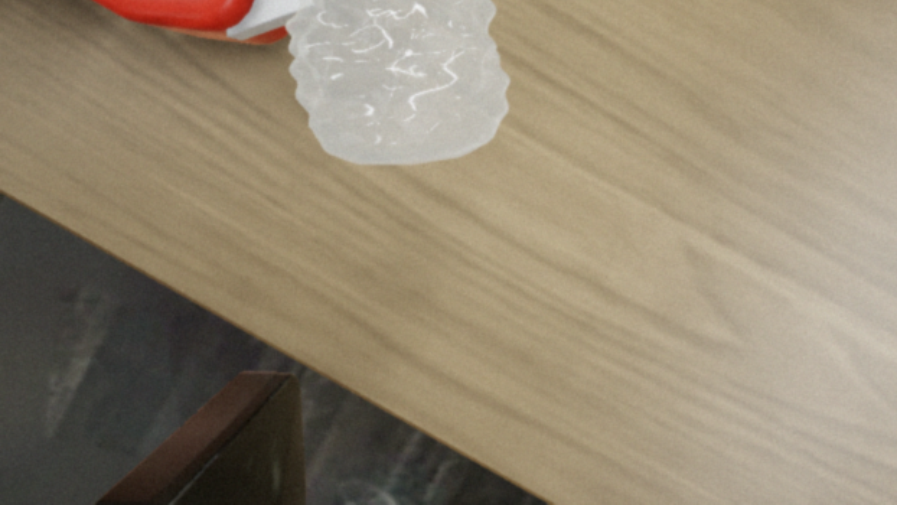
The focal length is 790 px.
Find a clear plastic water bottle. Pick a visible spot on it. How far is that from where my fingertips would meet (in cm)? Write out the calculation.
Where the fingertips would meet: pixel (606, 398), depth ≈ 12.2 cm
Clear plastic water bottle: pixel (400, 100), depth ≈ 21.7 cm
Ahead = object depth − fingertip depth = 21.7 − 12.2 = 9.5 cm
Right of the fingertips ≈ -5.0 cm
Down from the fingertips ≈ -5.7 cm
Straight-line distance = √(ahead² + right² + down²) = √(9.5² + (-5.0)² + (-5.7)²) = 12.2 cm
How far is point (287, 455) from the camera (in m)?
0.101
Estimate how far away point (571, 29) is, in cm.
27.4
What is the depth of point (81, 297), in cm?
100.6
